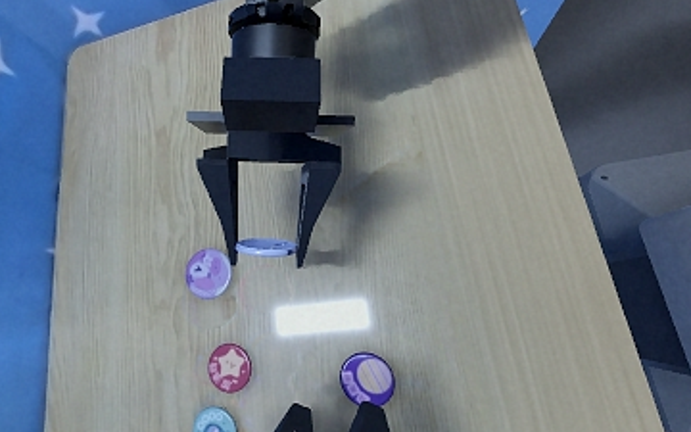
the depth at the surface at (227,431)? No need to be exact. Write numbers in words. Thirty-six centimetres
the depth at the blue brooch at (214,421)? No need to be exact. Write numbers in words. Thirty-six centimetres
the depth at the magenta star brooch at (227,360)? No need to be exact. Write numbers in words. Thirty-seven centimetres
